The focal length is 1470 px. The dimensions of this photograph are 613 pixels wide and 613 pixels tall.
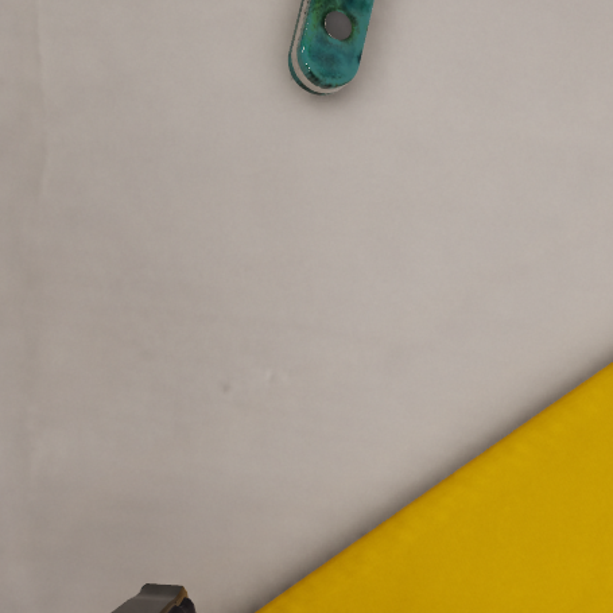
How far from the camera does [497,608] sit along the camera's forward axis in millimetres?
284

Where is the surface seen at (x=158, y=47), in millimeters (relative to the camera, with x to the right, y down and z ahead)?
(-28, -49, 289)

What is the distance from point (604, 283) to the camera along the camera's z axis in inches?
12.65

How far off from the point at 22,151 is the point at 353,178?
66 millimetres

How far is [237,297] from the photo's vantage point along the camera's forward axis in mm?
287

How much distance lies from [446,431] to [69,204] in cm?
8.7

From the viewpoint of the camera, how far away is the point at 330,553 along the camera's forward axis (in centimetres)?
28.5

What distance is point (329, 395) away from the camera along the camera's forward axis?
11.46 inches

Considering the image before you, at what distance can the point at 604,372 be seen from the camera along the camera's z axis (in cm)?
30.8

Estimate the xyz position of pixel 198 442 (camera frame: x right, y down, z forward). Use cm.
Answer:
(-2.0, 2.6, 27.9)

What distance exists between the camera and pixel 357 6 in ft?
0.981

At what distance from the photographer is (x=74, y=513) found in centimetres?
26.8

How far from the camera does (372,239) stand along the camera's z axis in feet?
0.986

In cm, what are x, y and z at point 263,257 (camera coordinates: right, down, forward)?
(-0.8, -0.9, 29.0)

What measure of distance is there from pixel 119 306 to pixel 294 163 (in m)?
0.047
